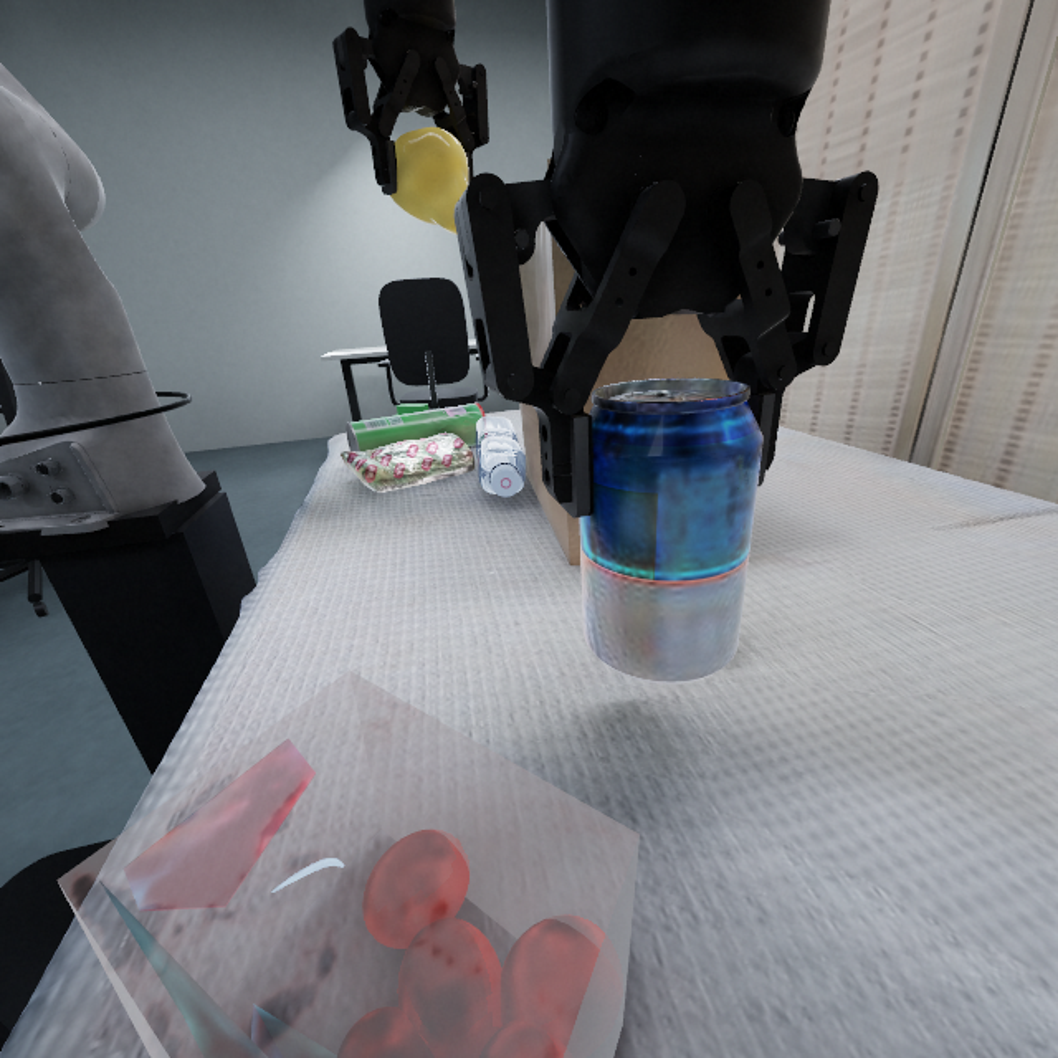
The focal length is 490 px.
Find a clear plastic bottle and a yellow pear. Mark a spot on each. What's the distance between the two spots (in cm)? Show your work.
Clear plastic bottle: at (488, 432), depth ≈ 62.6 cm
Yellow pear: at (427, 179), depth ≈ 43.1 cm
Difference across the image ≈ 18.8 cm
Depth difference = 62.6 - 43.1 = 19.5 cm
Straight-line distance = sqrt(difference across the image^2 + depth difference^2) = sqrt(18.8^2 + 19.5^2) = 27.1 cm
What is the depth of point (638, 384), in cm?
20.0
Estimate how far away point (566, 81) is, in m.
0.13
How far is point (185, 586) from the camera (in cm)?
55.6
